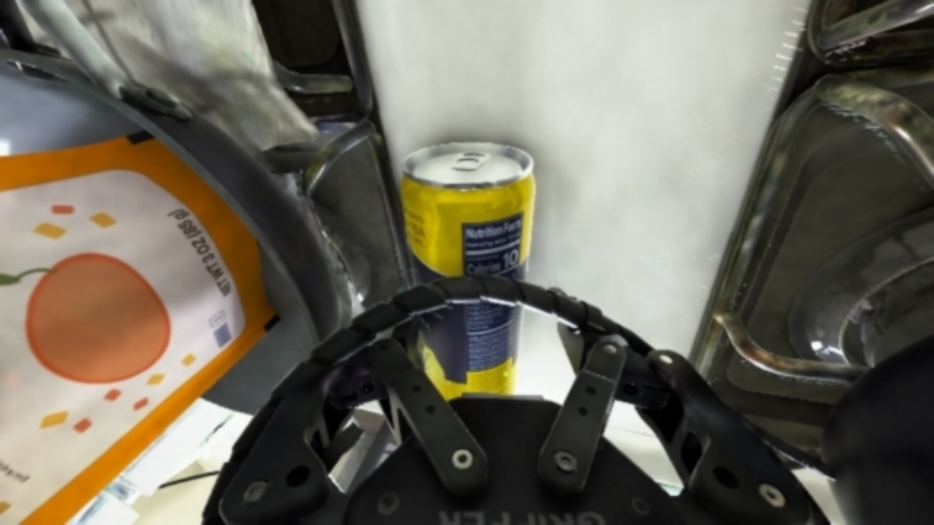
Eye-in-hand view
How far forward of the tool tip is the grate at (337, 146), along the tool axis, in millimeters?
About 9 millimeters.
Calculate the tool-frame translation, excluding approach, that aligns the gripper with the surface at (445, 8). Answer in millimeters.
The gripper should go 20 millimeters to the left and 133 millimeters up.
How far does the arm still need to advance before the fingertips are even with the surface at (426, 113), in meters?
The surface at (426, 113): 0.024 meters.
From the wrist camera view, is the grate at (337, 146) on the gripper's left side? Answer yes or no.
Yes.
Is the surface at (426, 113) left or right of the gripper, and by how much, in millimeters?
I'd say 31 millimeters to the left.
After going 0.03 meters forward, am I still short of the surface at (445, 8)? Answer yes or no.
No.
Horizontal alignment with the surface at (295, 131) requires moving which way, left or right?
Going by the photo, left.
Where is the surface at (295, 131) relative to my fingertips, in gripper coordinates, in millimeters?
Using the gripper's own axes, the move from the fingertips to the surface at (295, 131) is 93 millimeters to the left, 85 millimeters up and 16 millimeters forward.
